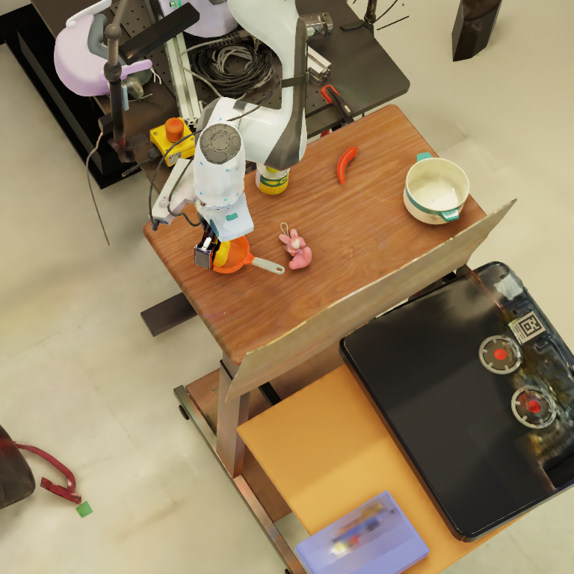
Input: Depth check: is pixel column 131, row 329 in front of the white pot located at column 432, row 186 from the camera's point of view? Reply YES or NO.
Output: NO
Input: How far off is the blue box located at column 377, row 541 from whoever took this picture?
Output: About 233 cm.
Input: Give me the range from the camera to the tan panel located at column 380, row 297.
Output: It's about 242 cm away.
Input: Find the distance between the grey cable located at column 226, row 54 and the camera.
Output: About 274 cm.
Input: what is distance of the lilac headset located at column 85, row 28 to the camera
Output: 268 cm or so.
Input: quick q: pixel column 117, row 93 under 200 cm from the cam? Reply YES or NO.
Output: NO
